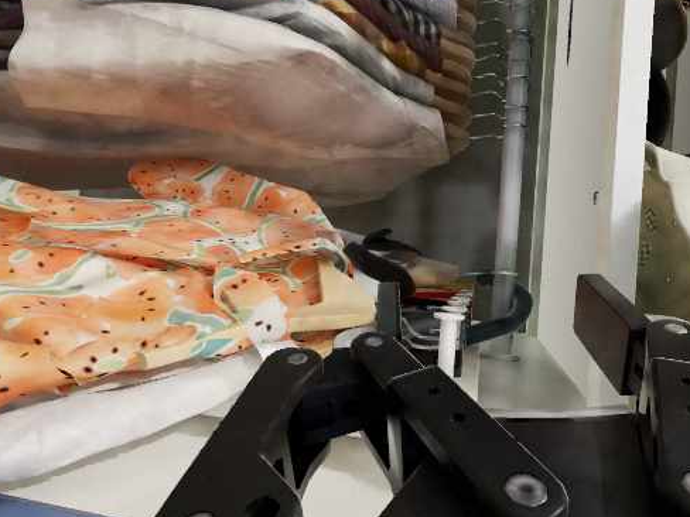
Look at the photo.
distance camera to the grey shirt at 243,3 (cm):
47.1
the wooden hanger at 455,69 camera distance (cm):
61.0
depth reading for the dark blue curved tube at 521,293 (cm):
62.1
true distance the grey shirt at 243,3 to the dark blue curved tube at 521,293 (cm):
44.7
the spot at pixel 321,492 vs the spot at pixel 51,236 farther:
spot at pixel 51,236
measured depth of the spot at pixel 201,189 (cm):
67.8
